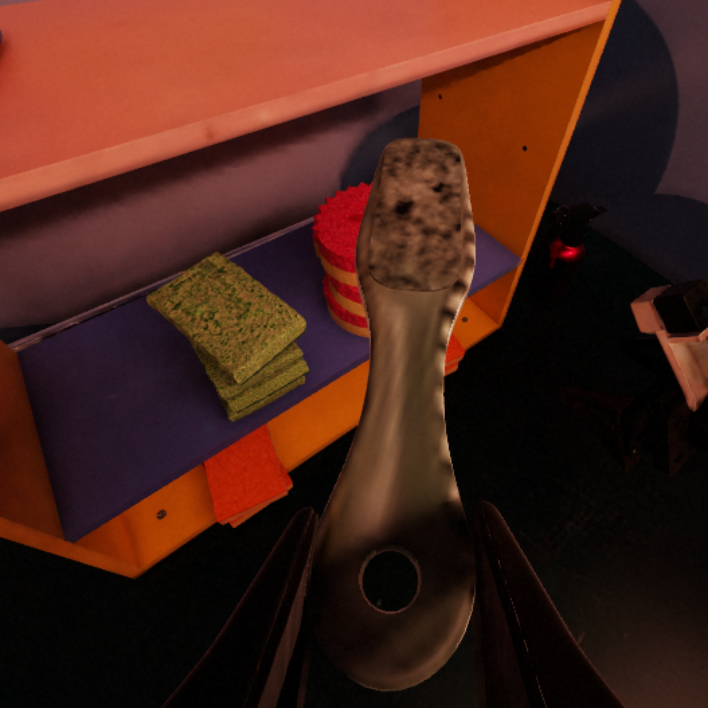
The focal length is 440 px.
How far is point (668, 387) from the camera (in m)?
0.347
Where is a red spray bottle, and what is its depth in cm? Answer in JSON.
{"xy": [558, 278], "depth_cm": 60.7}
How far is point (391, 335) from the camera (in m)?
0.121
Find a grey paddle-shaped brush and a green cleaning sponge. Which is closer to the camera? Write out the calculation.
Grey paddle-shaped brush: pixel (396, 496), depth ≈ 9.6 cm
Green cleaning sponge: pixel (212, 288), depth ≈ 36.1 cm
Depths: 9.6 < 36.1
Closer to the camera: grey paddle-shaped brush
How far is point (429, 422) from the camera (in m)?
0.106
